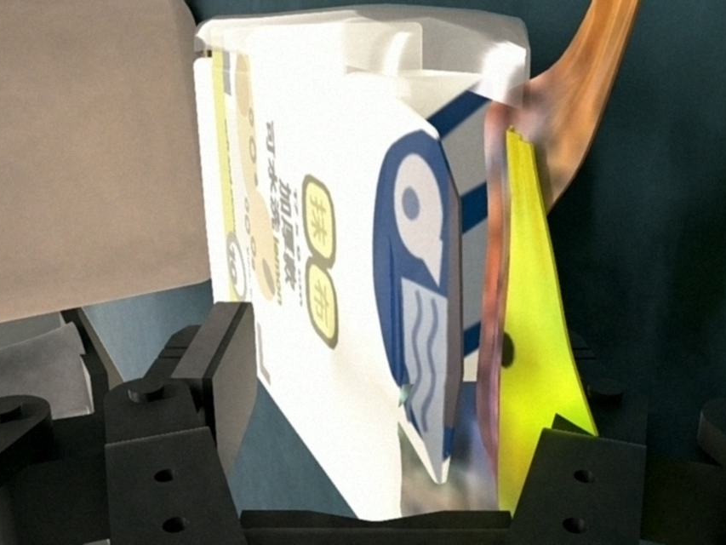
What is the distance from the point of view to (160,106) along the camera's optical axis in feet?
1.045

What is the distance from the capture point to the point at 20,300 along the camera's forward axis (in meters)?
0.300

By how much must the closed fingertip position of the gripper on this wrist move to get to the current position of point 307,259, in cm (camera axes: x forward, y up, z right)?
(2.2, 1.9, -1.5)

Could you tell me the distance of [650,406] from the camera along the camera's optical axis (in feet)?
0.473

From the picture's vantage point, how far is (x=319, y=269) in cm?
16.9

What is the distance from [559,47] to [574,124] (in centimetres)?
5.7

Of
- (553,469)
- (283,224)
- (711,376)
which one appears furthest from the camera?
(283,224)

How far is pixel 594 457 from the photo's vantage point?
86 mm

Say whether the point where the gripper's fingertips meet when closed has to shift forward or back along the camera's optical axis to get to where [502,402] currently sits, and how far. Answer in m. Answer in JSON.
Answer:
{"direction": "back", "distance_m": 0.037}

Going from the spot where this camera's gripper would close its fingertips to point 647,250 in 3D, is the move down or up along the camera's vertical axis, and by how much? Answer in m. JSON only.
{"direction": "up", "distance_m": 0.020}

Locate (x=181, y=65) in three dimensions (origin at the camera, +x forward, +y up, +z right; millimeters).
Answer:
(323, 86, -76)

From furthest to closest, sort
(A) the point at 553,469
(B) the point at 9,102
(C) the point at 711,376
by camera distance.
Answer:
(B) the point at 9,102
(C) the point at 711,376
(A) the point at 553,469

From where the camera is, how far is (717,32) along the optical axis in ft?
0.393

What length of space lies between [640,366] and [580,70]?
0.068 metres

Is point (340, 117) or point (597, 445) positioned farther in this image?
point (340, 117)

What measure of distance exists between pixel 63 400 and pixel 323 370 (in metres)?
0.638

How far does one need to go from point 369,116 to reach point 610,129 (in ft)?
0.152

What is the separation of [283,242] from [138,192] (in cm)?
14.5

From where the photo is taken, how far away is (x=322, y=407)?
0.181 metres

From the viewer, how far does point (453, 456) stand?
13.3 centimetres

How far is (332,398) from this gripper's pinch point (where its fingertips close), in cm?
2.5

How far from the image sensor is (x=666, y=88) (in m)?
0.130

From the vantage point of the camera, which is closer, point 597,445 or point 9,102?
point 597,445

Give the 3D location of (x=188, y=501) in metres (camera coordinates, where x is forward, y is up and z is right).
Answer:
(0.079, -0.023, -0.018)

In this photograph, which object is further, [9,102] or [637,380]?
[9,102]

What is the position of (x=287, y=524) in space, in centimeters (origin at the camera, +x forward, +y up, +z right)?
(8.6, -2.8, -0.9)

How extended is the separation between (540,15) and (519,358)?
7.8 cm
